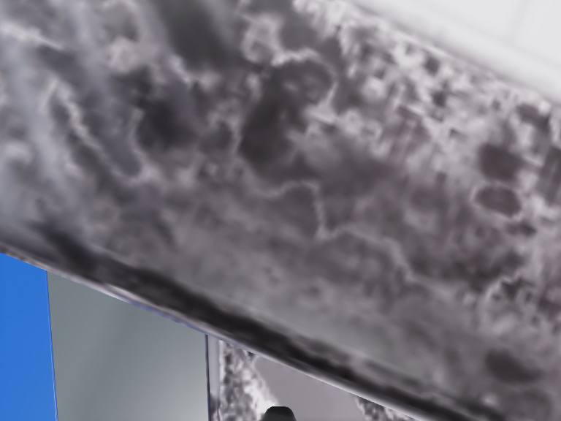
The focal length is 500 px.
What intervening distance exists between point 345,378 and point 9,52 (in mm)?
69

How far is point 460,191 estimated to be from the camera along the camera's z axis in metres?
0.078

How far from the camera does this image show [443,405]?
77mm

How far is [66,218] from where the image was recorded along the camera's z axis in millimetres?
72

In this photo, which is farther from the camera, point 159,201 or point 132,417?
point 132,417

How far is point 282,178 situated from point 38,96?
0.037 meters

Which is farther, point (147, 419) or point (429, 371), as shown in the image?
point (147, 419)

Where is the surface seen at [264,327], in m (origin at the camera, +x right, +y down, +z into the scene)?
(-0.002, 0.017, 0.075)

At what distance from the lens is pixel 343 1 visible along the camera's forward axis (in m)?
0.079

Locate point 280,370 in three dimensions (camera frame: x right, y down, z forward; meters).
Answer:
(0.000, 0.074, 0.232)

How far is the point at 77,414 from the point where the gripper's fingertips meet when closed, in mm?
293

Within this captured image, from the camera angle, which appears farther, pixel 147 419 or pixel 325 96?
pixel 147 419

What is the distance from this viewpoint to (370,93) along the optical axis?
78 millimetres

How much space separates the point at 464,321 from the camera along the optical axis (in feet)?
0.252

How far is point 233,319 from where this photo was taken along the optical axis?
2.94 inches

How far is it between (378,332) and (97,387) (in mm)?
321

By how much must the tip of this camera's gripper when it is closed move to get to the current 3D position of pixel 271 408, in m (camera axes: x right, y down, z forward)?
(-0.002, -0.007, -0.005)

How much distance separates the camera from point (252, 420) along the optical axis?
0.754 feet

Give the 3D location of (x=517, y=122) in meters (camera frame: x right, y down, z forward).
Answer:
(0.038, -0.014, 0.079)

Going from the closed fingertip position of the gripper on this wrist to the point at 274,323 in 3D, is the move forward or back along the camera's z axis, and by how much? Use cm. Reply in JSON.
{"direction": "back", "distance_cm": 2.9}

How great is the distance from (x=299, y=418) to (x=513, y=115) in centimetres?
19.0

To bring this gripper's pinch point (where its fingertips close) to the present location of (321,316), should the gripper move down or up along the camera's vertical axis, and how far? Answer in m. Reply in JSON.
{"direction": "up", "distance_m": 0.030}

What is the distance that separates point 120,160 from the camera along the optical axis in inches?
2.86
